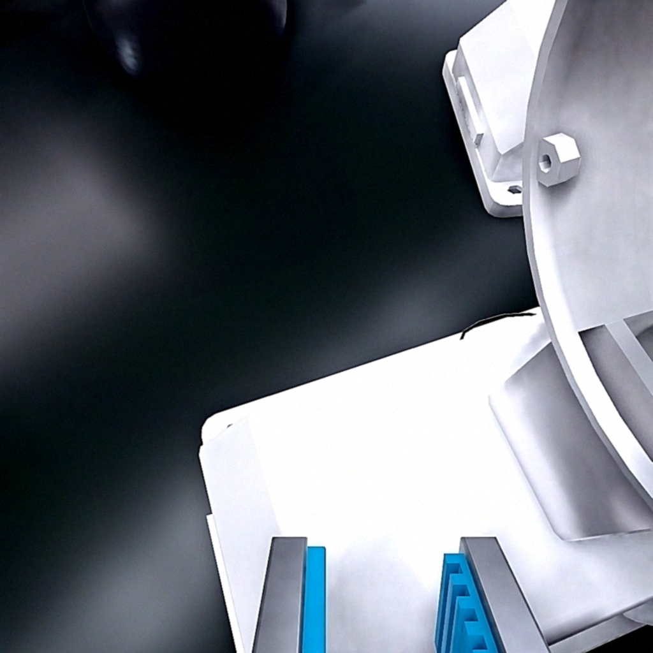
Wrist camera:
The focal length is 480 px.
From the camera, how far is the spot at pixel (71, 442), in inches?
Around 6.3 inches.
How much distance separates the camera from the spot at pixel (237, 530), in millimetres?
I'd say 122 millimetres.
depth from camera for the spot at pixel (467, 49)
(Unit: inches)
Approximately 8.3 inches.
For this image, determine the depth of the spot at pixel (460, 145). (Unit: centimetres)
21.8 centimetres.
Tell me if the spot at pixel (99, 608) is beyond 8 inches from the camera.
Nope
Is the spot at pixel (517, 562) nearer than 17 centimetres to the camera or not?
Yep
